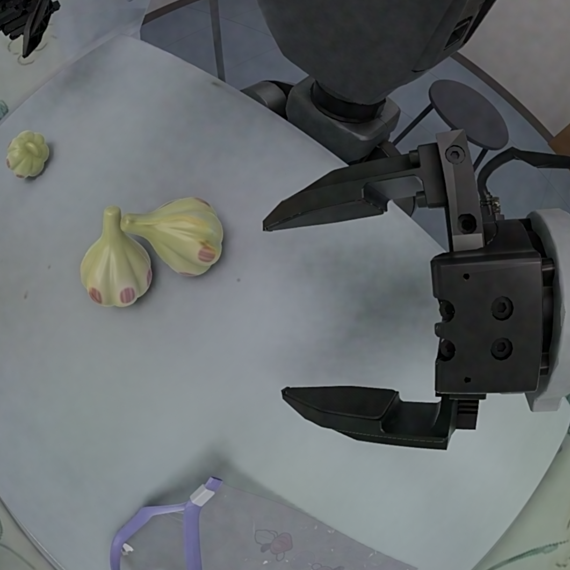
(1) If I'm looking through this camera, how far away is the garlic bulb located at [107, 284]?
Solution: about 7.3 inches
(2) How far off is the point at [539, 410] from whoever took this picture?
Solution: about 2.4 inches
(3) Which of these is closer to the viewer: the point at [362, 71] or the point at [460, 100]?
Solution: the point at [362, 71]
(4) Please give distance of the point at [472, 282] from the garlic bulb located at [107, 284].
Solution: about 8.5 inches
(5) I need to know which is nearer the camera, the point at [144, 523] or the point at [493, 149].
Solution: the point at [144, 523]
